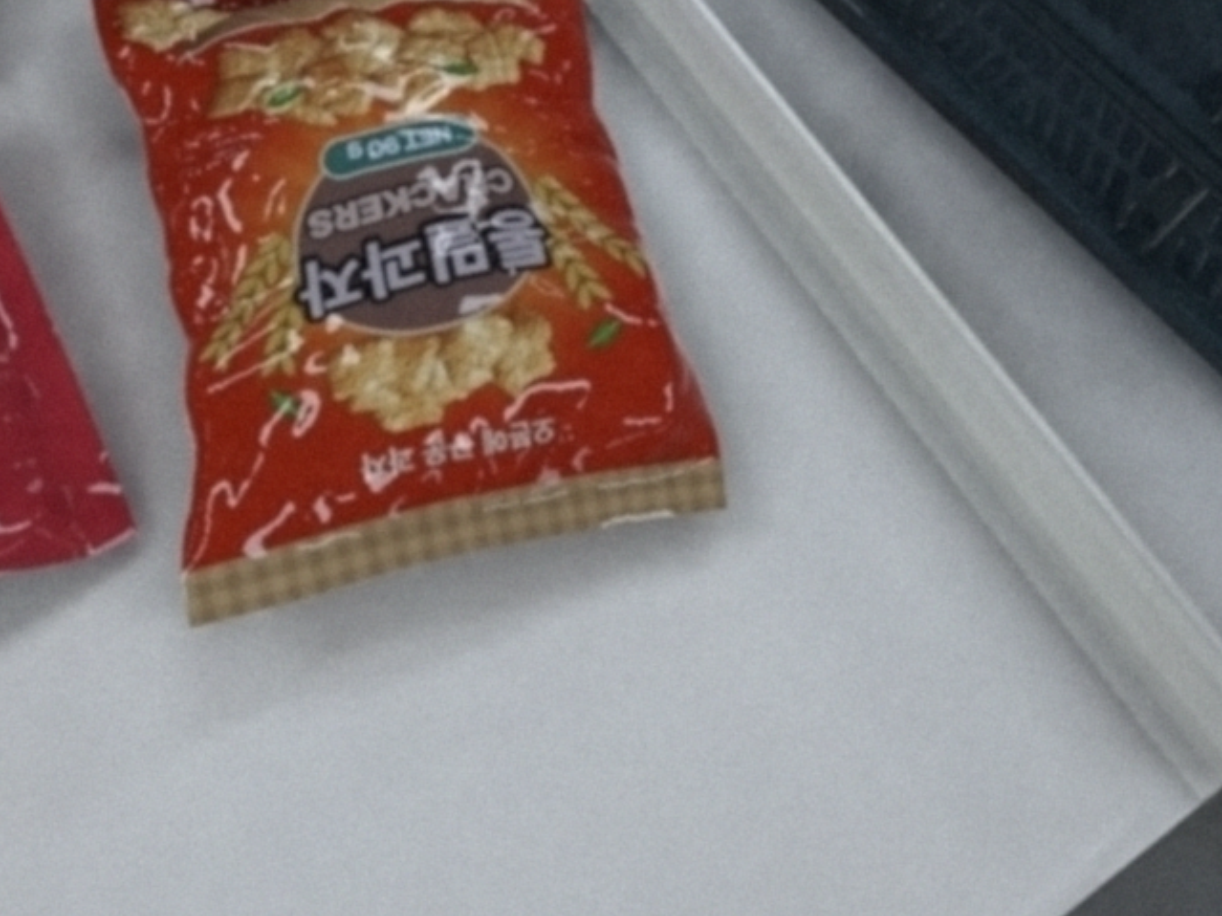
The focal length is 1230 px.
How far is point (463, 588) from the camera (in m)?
0.38
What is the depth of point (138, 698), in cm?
36.0
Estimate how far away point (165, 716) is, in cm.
35.8
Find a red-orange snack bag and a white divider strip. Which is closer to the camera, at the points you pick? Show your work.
Red-orange snack bag: pixel (381, 370), depth ≈ 35.3 cm
White divider strip: pixel (972, 421), depth ≈ 38.8 cm
Comparison: 35.3 < 38.8
Closer: red-orange snack bag
